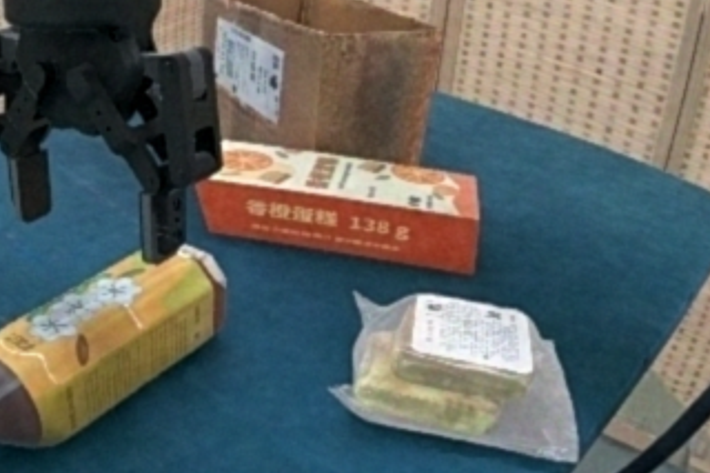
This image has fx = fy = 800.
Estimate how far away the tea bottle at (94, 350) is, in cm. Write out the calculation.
True size ~ 6.6 cm
Endpoints: (59, 297), (125, 397)
Size in the image = sqrt((125 - 59)**2 + (397 - 297)**2) = 120 px
Depth = focal length * true size / size in the image = 800 * 6.6 / 120 = 44.0 cm
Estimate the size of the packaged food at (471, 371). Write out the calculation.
True size ~ 13.2 cm
Endpoints: (352, 346), (567, 392)
Size in the image = sqrt((567 - 352)**2 + (392 - 346)**2) = 220 px
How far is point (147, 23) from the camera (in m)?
0.335
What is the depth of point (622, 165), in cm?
86.5
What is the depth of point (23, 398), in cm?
37.8
